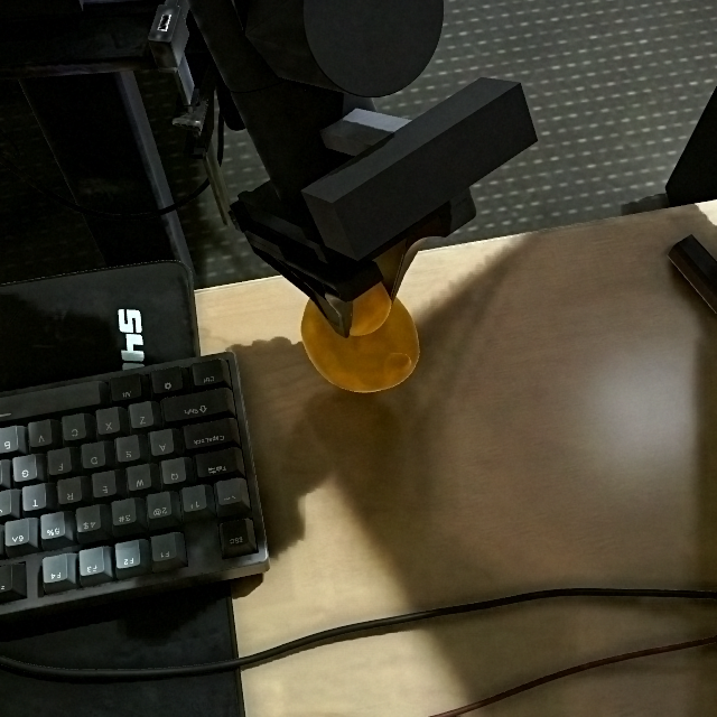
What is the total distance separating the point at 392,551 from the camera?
0.562 meters

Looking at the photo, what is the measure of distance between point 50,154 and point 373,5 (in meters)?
1.363

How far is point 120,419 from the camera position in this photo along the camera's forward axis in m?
0.560

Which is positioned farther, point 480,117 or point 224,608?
point 224,608

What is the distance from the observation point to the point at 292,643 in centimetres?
53.4

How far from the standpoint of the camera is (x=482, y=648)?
54.0 cm

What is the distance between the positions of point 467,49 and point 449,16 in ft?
0.258

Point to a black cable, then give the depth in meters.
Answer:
(520, 597), 0.546 meters

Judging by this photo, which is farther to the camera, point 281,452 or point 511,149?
point 281,452

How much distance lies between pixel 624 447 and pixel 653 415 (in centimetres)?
2.9

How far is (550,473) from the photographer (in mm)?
581

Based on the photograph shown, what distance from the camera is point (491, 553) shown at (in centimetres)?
56.1

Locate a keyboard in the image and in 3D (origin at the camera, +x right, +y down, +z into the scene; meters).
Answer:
(146,509), at (-0.116, 0.082, 0.538)

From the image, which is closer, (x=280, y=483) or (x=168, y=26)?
(x=280, y=483)

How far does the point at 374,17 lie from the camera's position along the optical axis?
0.342 metres

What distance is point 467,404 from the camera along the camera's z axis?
23.54 inches

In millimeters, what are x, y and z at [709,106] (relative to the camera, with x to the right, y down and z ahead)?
(482, -345, 1354)

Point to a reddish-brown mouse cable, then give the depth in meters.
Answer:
(464, 710), 0.524 meters

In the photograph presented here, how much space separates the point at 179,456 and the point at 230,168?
109.1 cm

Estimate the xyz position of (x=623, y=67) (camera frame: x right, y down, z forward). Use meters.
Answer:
(0.447, -0.490, 1.663)
